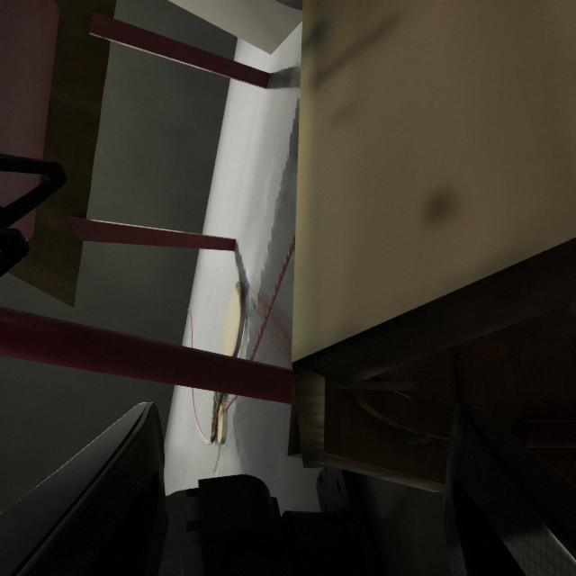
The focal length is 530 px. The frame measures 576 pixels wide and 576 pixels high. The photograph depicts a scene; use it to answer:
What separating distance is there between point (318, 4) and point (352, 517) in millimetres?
486

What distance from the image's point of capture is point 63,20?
3.611 feet

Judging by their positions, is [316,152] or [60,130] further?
[60,130]

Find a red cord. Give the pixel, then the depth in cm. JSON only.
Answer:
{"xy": [279, 280], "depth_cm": 96.9}

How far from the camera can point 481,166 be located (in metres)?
0.052

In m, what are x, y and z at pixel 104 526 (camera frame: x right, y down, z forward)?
(-0.024, 0.031, 0.069)

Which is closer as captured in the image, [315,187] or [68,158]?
[315,187]

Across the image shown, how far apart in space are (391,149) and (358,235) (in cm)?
1.1

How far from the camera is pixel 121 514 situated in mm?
75

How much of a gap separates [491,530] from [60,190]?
1.249m

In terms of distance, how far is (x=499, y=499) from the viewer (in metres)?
0.071

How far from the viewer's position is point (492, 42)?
5.8cm

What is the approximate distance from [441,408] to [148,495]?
0.083 metres

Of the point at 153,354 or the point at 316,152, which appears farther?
the point at 153,354

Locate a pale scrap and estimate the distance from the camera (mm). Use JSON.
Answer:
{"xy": [224, 418], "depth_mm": 1271}

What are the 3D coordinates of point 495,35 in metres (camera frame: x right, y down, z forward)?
(0.023, -0.027, 0.058)

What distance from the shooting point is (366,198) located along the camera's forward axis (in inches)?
2.48

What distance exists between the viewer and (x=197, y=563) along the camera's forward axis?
437 millimetres

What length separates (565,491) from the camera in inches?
2.64

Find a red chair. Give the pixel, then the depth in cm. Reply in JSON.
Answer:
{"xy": [45, 337], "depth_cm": 53.9}
